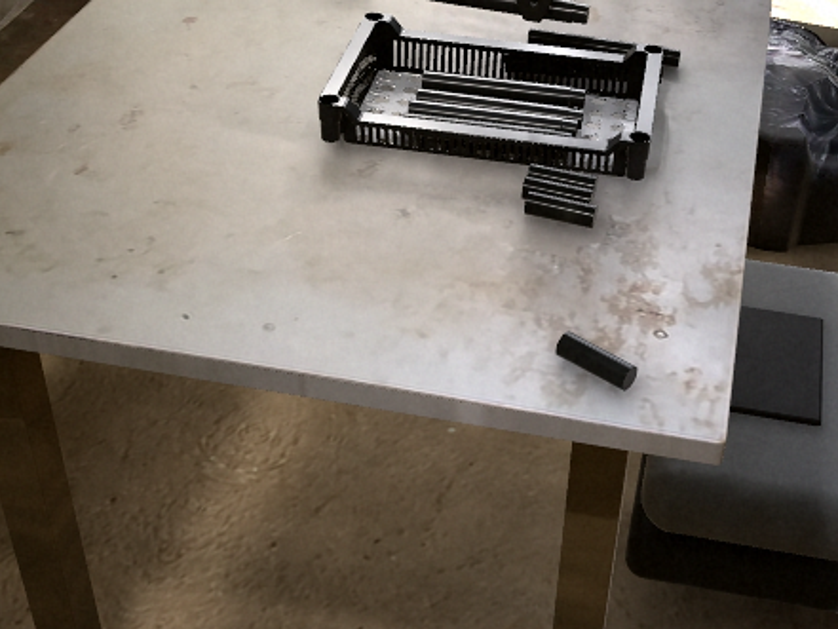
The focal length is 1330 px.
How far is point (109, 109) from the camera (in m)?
1.075
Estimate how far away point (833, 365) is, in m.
1.586
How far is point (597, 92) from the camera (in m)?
1.141
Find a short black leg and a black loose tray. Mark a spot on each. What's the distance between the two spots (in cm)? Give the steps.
Short black leg: at (580, 217), depth ≈ 97.2 cm
Black loose tray: at (645, 56), depth ≈ 111.7 cm
Gap across the image ≈ 16.1 cm
Depth gap = 111.7 − 97.2 = 14.5 cm
Distance = √(gap across the image² + depth gap²) = √(16.1² + 14.5²) = 21.7 cm
